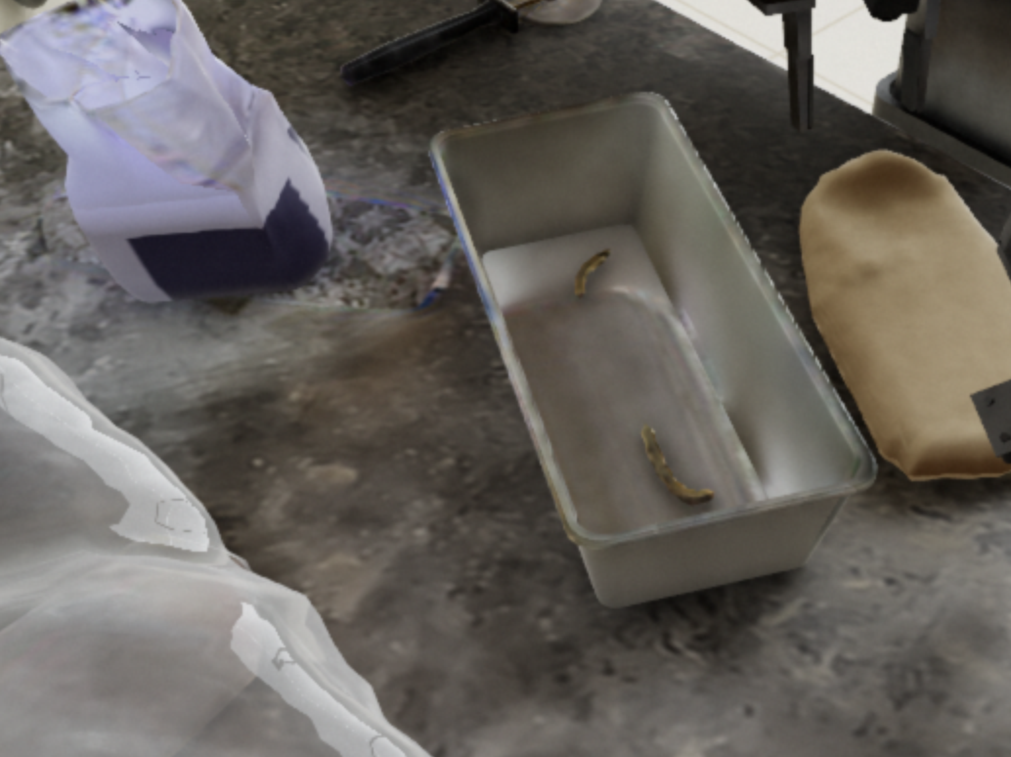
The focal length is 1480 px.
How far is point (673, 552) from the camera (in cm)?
62.4
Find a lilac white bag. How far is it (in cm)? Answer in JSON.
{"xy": [116, 96], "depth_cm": 81.3}
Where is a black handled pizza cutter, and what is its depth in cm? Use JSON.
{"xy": [554, 4], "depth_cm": 101.0}
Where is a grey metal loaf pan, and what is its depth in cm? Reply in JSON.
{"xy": [789, 454], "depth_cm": 67.9}
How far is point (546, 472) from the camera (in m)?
0.62
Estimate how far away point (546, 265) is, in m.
0.83
